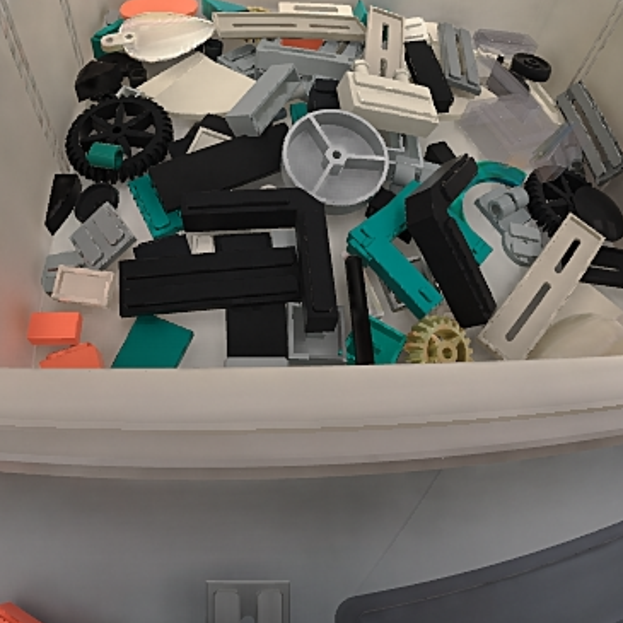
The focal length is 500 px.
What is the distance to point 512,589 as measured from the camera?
0.13 m

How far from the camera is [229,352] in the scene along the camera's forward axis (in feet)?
0.42

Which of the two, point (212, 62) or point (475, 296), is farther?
point (212, 62)

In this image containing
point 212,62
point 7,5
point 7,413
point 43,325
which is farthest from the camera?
point 212,62

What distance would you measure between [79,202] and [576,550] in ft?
0.63

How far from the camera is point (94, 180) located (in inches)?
5.81

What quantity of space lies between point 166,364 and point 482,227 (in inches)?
4.48

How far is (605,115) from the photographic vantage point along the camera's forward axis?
17.0 centimetres

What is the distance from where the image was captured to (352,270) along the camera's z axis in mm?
139

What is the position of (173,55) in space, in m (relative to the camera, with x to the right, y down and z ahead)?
(-0.049, -0.097, 0.166)

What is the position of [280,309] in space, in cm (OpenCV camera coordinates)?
(-0.8, 0.0, 13.5)

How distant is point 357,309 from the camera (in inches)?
5.25

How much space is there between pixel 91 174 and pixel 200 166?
3.6 cm

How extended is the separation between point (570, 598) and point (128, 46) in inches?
9.86

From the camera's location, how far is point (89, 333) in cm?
13.2

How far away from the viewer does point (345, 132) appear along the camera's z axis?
0.15m

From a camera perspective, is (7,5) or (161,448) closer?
(161,448)
